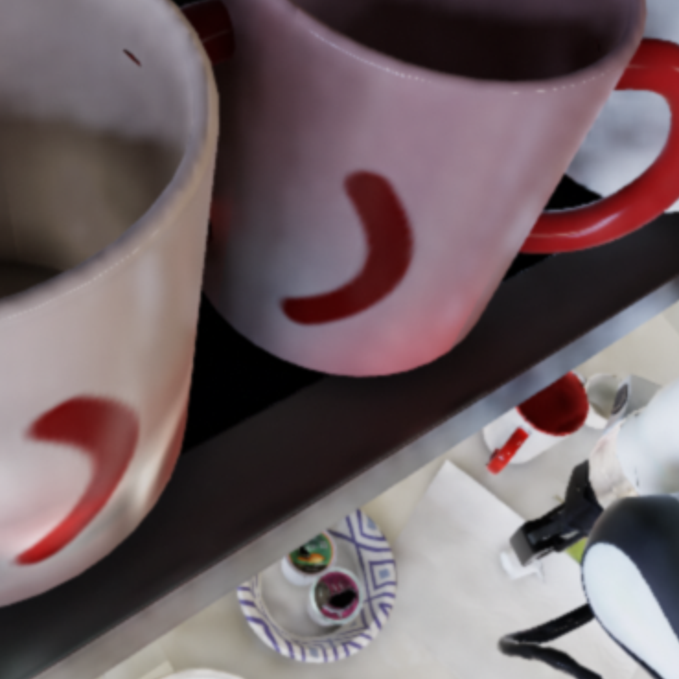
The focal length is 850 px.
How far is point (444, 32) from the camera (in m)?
0.214
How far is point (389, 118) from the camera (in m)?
0.139
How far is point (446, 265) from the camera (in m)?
0.173
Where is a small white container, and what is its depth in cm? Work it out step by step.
Pixel: (337, 597)
Opposite edges: (334, 566), (334, 625)
Size in the image = 625 - 566 = 59 px
Physical size ≈ 5.1 cm
Depth = focal length × physical size / size in the image = 850 × 5.1 / 59 = 73.5 cm
